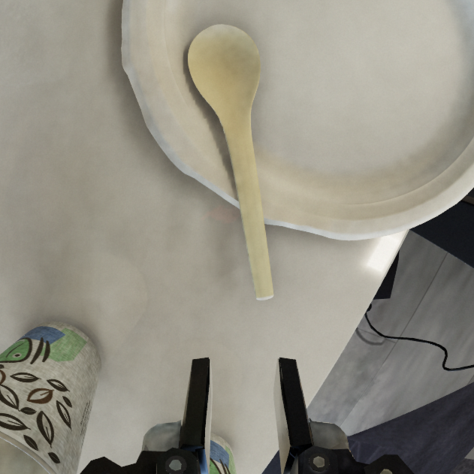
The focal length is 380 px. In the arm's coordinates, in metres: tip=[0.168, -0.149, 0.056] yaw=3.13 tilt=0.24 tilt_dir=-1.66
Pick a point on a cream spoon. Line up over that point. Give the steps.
Cream spoon: pixel (212, 53)
Going straight down, the gripper lands at: (235, 281)
Gap right in the image ≈ -0.012 m
Gap up in the image ≈ 0.129 m
Image right, in the arm's axes = (cos(yaw), sin(yaw)) = (cos(3.13), sin(3.13)) = (-1.000, 0.012)
Image up, in the arm's axes = (-sin(yaw), cos(yaw)) = (-0.012, -1.000)
Move = gap right × image right + gap up × image up = -0.012 × (-1.000, 0.012) + 0.129 × (-0.012, -1.000) = (0.010, -0.129) m
Goal = tip + move = (0.168, -0.149) + (0.010, -0.129) = (0.178, -0.278) m
Length of the move = √(0.010² + (-0.129)²) = 0.129 m
Lined up before moving (within 0.02 m)? 0.129 ≥ 0.02, so no
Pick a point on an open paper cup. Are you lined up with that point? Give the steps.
Open paper cup: pixel (34, 384)
Going straight down, the gripper lands at: (235, 281)
Gap right in the image ≈ -0.101 m
Gap up in the image ≈ -0.024 m
Image right, in the arm's axes = (cos(yaw), sin(yaw)) = (cos(3.13), sin(3.13)) = (-1.000, 0.012)
Image up, in the arm's axes = (-sin(yaw), cos(yaw)) = (-0.012, -1.000)
Move = gap right × image right + gap up × image up = -0.101 × (-1.000, 0.012) + (-0.024) × (-0.012, -1.000) = (0.101, 0.023) m
Goal = tip + move = (0.168, -0.149) + (0.101, 0.023) = (0.269, -0.126) m
Length of the move = √(0.101² + 0.023²) = 0.104 m
Lined up (within 0.02 m)? 0.104 ≥ 0.02, so no
